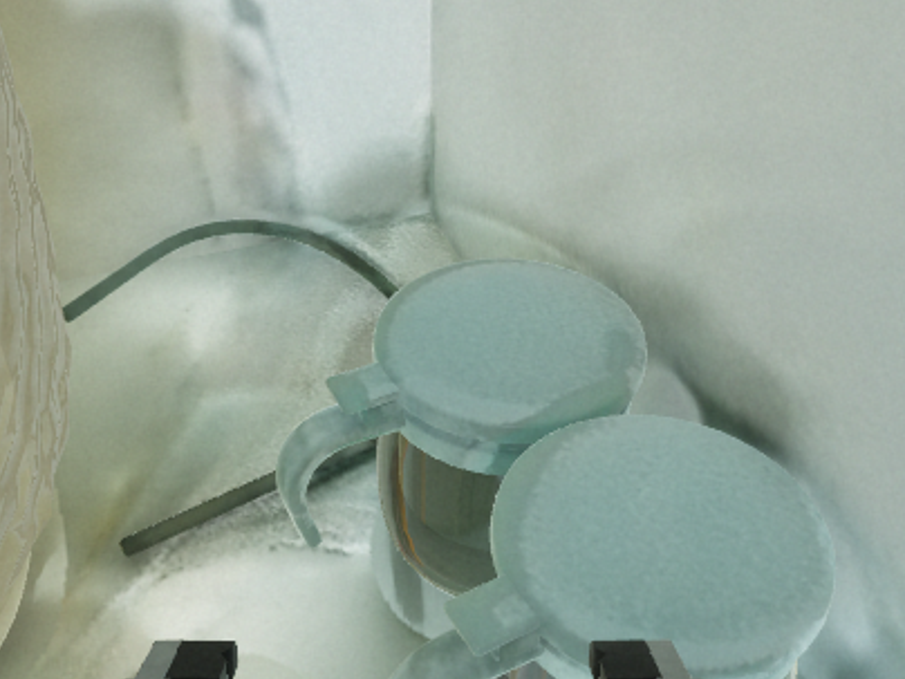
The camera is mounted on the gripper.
1. Along the gripper's pointing direction, would the dark cord at (97, 296) lie beyond a 40 cm advance?
No
2. In which lateral direction, left or right, does the surface at (361, 384) sit relative to the gripper? Answer in a sentence.
The lateral correction needed for the surface at (361, 384) is to the left.
3. Gripper needs to face the dark cord at (97, 296). What's the shift across and up/down? Answer in a sentence.
The planar move that aligns the end effector with the dark cord at (97, 296) is 13.7 cm to the left and 3.6 cm up.
